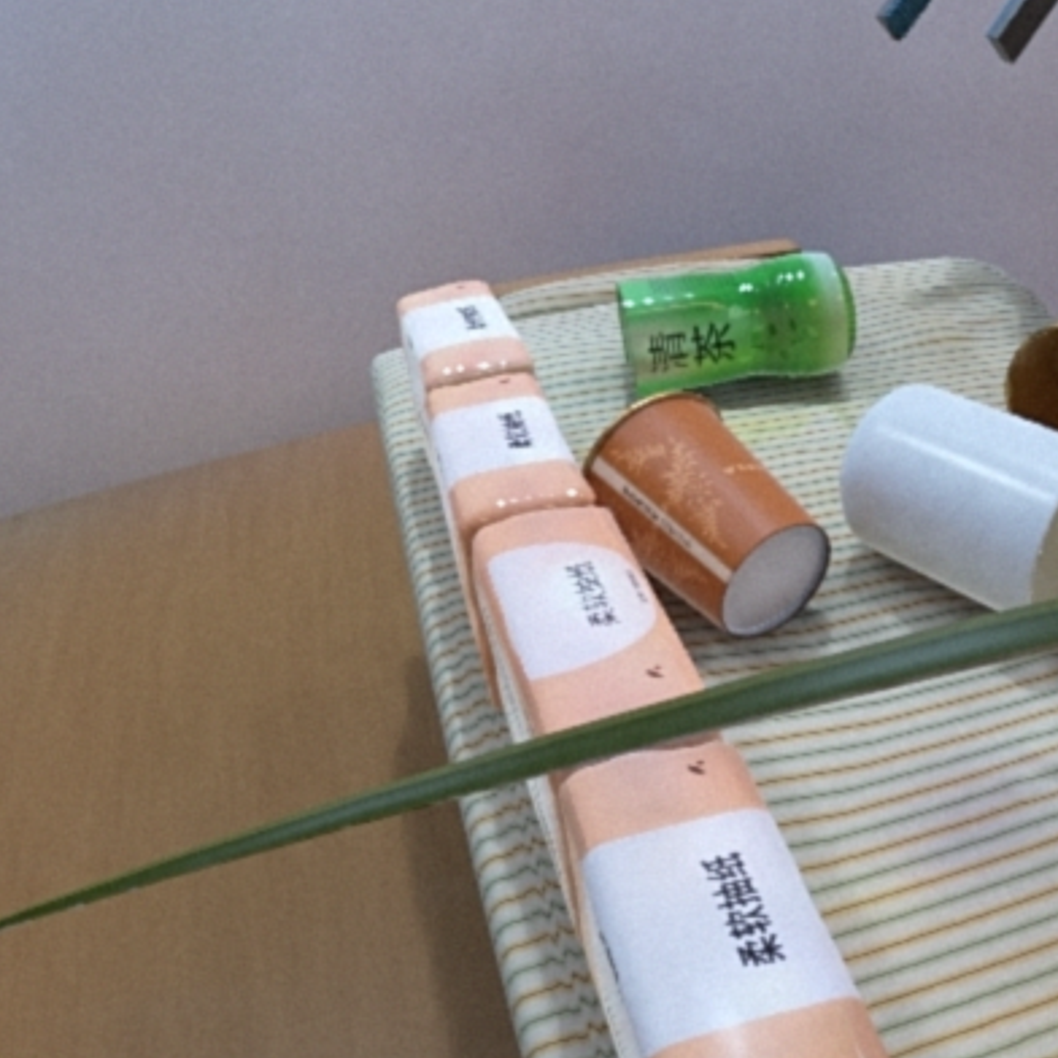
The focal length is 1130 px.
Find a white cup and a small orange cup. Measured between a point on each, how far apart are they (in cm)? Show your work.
White cup: pixel (945, 452), depth: about 41.4 cm
Small orange cup: pixel (775, 557), depth: about 42.0 cm
Offset across the image: about 7.6 cm
Depth offset = 42.0 - 41.4 = 0.6 cm
Straight-line distance = sqrt(offset across the image^2 + depth offset^2) = sqrt(7.6^2 + 0.6^2) = 7.6 cm
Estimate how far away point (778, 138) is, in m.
1.193
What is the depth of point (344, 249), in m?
1.128
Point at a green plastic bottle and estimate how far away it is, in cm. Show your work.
Position in the image: (716, 319)
Edge pixels: (731, 269), (744, 377)
Span in pixels = sqrt((744 - 731)^2 + (377 - 269)^2) = 109 px
True span: about 5.9 cm
Distance from the camera = focal length * true span / span in pixels = 1130 * 5.9 / 109 = 61.2 cm
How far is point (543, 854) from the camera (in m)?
0.363
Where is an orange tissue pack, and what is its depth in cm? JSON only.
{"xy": [711, 959], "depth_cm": 22.7}
